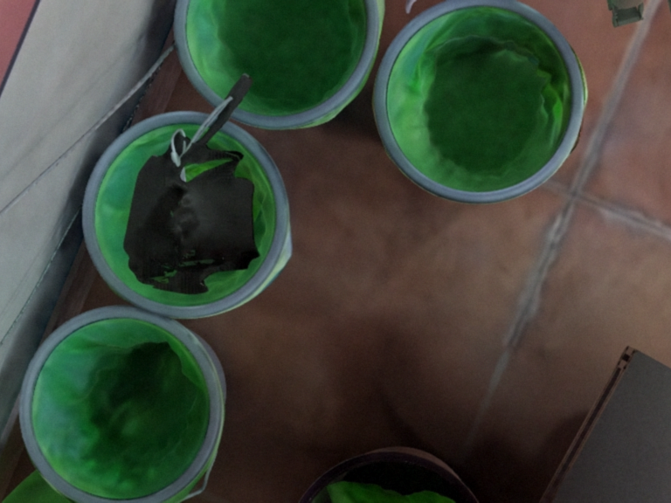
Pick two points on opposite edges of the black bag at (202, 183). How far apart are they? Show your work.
True size ≈ 15.0 cm
Opposite edges: (135, 183), (253, 183)
Apparent size = 253 - 135 = 118 px
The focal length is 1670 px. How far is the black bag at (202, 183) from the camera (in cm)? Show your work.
Distance from the camera = focal length × true size / apparent size = 1670 × 15.0 / 118 = 212.3 cm
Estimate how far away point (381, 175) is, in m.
2.39
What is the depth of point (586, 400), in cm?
236.4
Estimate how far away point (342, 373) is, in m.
2.40
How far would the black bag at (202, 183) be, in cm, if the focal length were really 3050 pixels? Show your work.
Distance from the camera = focal length × true size / apparent size = 3050 × 15.0 / 118 = 387.7 cm
